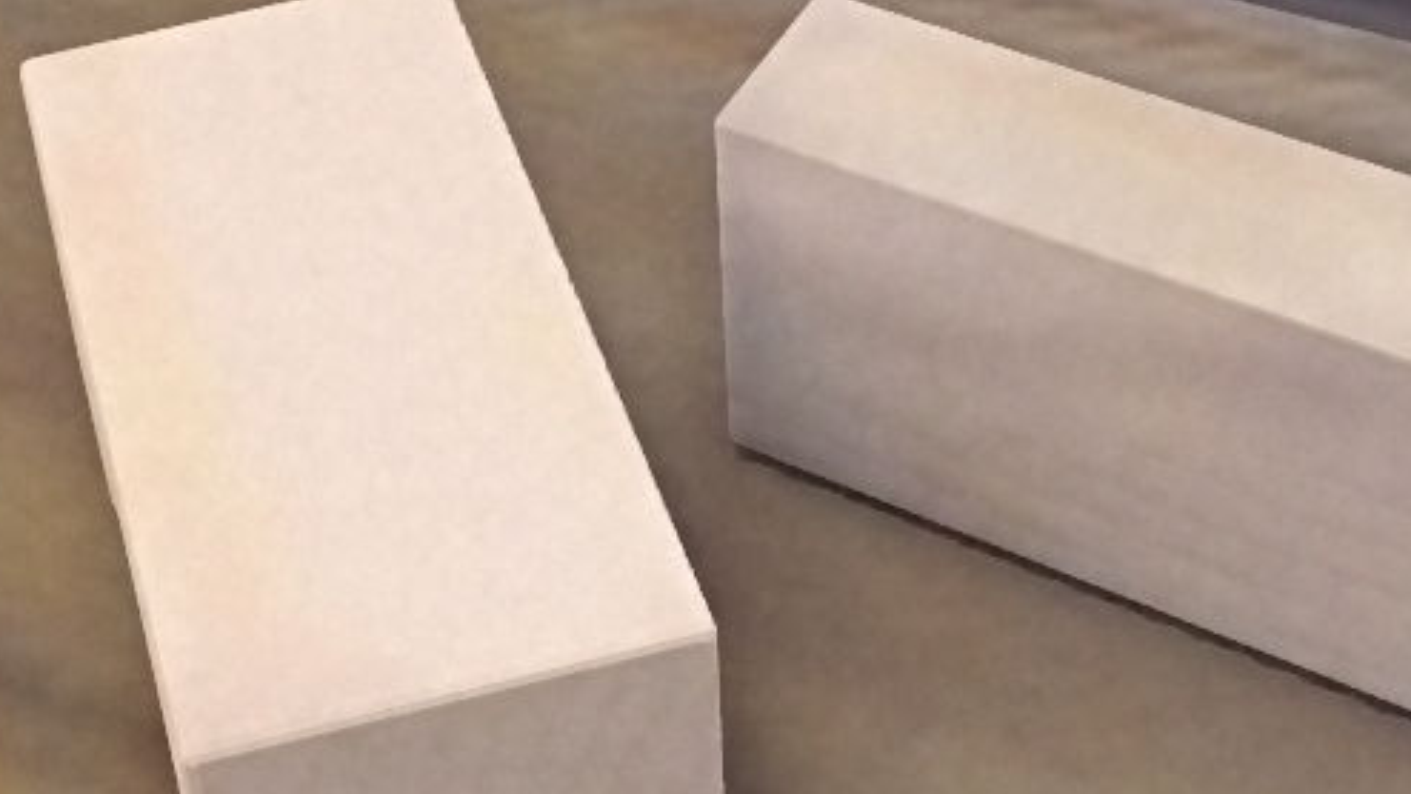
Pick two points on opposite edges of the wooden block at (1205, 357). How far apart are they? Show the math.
Real size ≈ 3.2 cm
Edges: (1129, 599), (1276, 134)
Size in pixels = √((1276 - 1129)² + (599 - 134)²) = 488 px
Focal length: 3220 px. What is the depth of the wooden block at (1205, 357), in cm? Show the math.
Depth = focal length · real size / size in pixels = 3220 · 3.2 / 488 = 21.1 cm
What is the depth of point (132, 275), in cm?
19.6
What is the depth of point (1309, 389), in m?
0.187
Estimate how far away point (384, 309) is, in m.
0.192
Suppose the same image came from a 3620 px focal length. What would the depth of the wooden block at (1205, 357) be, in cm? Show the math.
Depth = focal length · real size / size in pixels = 3620 · 3.2 / 488 = 23.7 cm
